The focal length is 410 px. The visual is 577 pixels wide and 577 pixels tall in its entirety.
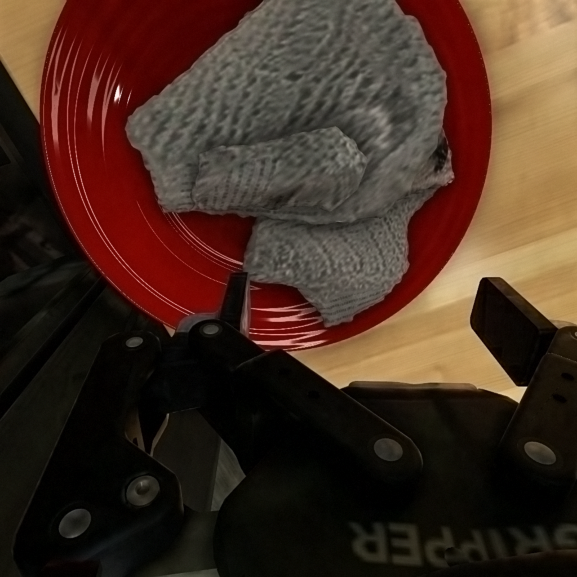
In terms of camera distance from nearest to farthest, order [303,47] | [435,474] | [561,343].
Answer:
[435,474], [561,343], [303,47]

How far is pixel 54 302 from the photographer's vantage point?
2.104ft

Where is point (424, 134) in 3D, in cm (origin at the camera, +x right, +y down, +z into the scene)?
(6.1, -6.9, 18.7)

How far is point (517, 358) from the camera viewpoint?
0.425ft

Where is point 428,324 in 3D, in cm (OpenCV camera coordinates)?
(11.1, 2.8, 32.7)

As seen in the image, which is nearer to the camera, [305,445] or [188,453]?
[305,445]

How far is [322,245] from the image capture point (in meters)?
0.254

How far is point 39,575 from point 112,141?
0.260 metres

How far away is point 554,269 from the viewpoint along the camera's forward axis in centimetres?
30.8

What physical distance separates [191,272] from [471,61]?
8.36 inches

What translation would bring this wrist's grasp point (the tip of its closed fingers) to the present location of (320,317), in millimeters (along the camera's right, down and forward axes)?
(-5, 24, 132)

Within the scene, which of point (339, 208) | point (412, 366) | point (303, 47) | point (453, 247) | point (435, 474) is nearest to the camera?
point (435, 474)

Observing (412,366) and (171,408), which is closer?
(171,408)

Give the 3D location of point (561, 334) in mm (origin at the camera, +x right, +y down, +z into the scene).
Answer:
(74, 13, 112)

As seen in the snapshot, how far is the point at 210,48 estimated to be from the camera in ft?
0.672

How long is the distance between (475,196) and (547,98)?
74 millimetres

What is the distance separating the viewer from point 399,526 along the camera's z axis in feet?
0.214

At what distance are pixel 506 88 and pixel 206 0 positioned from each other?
0.598ft

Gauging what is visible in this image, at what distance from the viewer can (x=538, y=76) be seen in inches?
9.83

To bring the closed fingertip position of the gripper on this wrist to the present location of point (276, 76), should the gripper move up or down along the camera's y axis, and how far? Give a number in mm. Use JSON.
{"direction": "up", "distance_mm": 100}

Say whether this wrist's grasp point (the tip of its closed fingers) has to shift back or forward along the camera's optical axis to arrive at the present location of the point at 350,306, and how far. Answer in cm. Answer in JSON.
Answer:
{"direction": "forward", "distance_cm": 10.7}

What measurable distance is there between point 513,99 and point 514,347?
7.69 inches

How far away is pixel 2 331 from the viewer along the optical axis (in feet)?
2.289

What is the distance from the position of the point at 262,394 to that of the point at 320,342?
0.720 feet

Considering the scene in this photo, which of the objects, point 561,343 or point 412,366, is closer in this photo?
point 561,343

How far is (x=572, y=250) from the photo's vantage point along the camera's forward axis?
0.989 feet

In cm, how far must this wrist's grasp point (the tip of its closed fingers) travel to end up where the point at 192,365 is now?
8.4
